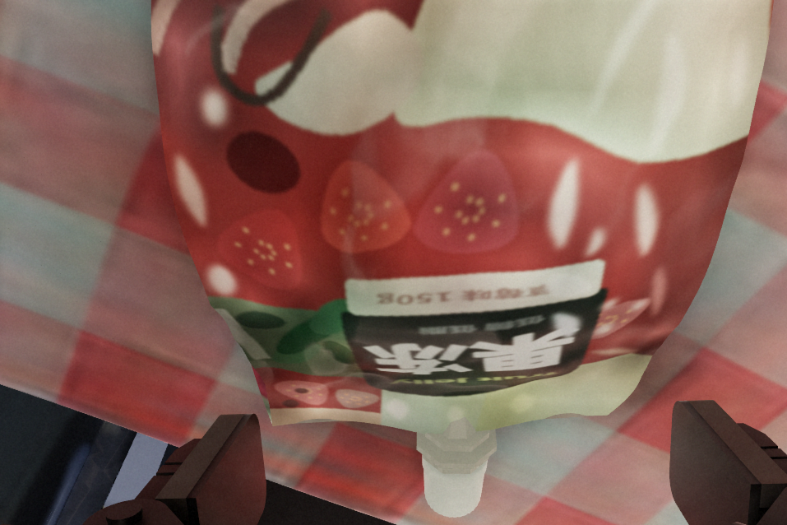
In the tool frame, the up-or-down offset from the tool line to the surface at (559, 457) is 16mm down.
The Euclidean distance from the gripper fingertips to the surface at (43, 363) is 97mm.
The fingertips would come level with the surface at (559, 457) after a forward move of 23mm.
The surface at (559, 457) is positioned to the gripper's right.
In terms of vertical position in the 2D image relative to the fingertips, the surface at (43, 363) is further up.
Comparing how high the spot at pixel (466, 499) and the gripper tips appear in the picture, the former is lower.
